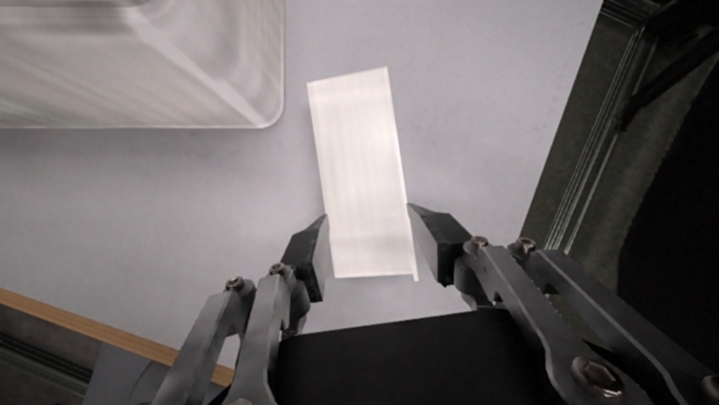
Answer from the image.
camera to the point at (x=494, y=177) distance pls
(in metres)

0.163 m

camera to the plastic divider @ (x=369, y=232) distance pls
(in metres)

0.140 m

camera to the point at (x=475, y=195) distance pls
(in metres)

0.163 m

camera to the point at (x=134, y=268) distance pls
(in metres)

0.164 m

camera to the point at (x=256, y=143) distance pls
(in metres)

0.163 m

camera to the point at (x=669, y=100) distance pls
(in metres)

0.807 m

